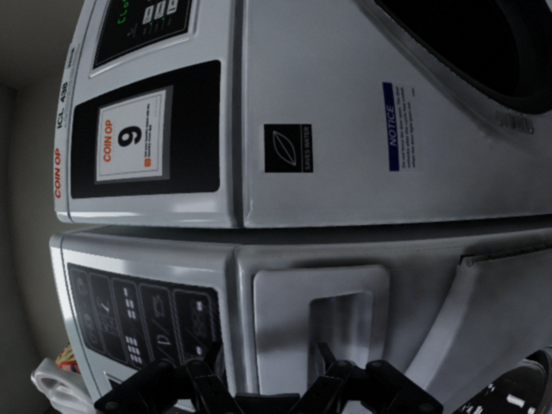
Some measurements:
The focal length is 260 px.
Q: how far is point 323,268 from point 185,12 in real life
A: 25.3 cm
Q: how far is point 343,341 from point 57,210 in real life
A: 34.3 cm
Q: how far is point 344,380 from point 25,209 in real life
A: 177.8 cm
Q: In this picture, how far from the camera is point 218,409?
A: 7.5 cm
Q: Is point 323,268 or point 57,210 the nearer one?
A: Point 323,268
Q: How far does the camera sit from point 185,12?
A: 18.8 cm
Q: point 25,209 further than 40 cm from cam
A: Yep
